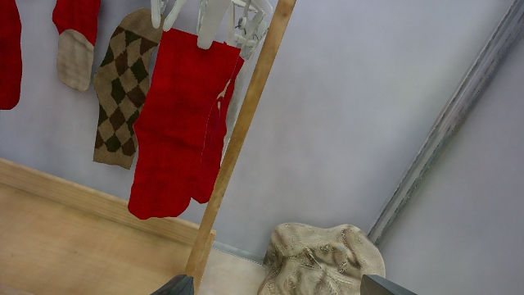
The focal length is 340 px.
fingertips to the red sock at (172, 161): 210 millimeters
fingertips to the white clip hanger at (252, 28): 274 millimeters
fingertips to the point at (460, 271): 407 millimeters
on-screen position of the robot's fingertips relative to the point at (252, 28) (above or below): below
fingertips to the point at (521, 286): 354 millimeters
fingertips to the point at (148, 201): 224 millimeters
